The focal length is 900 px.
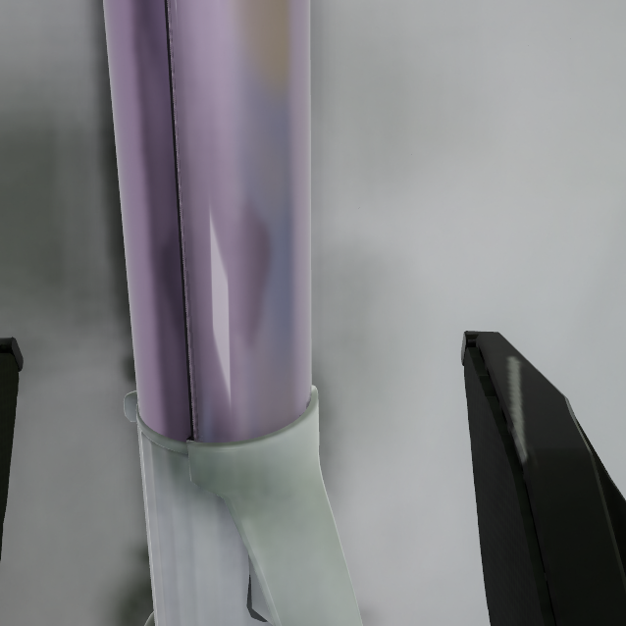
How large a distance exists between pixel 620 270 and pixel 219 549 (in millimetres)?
97

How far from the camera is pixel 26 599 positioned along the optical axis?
0.19m

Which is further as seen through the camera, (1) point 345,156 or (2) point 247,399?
(1) point 345,156

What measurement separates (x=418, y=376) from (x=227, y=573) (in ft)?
0.19

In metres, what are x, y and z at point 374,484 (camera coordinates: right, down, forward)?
(0.013, 0.036, 0.192)

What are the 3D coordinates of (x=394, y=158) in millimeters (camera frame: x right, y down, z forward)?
(15, -28, 161)

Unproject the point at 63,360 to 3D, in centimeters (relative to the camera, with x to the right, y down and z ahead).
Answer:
(-4.6, 0.9, 16.5)

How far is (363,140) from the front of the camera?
0.16 meters

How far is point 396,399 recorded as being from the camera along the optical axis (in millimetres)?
184

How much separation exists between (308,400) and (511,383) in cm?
4.7

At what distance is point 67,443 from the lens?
0.17 m

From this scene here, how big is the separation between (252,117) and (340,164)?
42 mm

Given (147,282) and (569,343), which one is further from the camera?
(569,343)

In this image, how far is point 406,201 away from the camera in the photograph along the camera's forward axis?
0.17m

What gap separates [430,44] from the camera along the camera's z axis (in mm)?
153

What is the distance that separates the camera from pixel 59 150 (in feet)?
0.48

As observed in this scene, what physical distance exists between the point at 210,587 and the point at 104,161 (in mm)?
73

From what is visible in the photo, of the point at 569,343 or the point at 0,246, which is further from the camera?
the point at 569,343

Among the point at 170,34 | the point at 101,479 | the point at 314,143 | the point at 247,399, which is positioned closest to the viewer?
the point at 170,34

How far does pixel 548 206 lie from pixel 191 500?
87 millimetres

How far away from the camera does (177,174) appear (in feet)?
0.40

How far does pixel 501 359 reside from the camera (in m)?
0.11

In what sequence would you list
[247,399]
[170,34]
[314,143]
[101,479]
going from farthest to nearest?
[101,479], [314,143], [247,399], [170,34]
